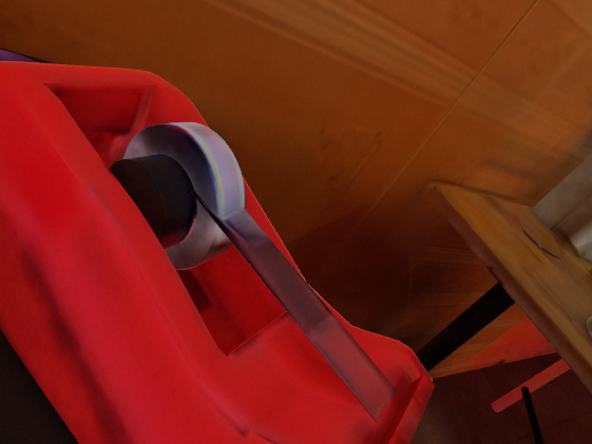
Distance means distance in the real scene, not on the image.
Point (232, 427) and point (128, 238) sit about 47 mm from each other.
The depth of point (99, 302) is 97 mm.
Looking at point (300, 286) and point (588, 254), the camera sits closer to point (300, 286).
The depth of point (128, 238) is 93 mm.
